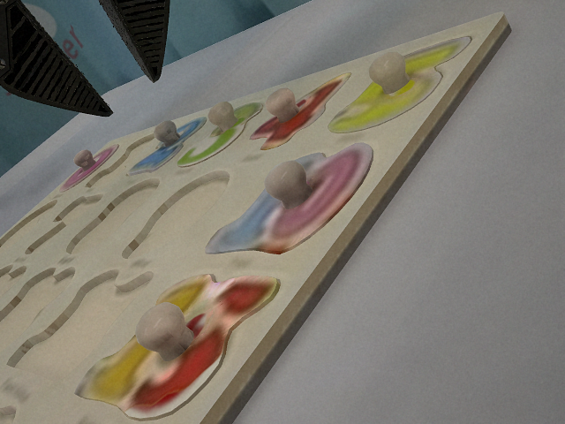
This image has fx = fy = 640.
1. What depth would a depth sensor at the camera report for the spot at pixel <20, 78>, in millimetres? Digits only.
251
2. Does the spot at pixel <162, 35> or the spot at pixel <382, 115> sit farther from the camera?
spot at pixel <162, 35>
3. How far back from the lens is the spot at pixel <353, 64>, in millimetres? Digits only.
240
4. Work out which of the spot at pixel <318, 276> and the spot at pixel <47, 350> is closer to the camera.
spot at pixel <318, 276>
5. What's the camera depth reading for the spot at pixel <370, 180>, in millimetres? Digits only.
156
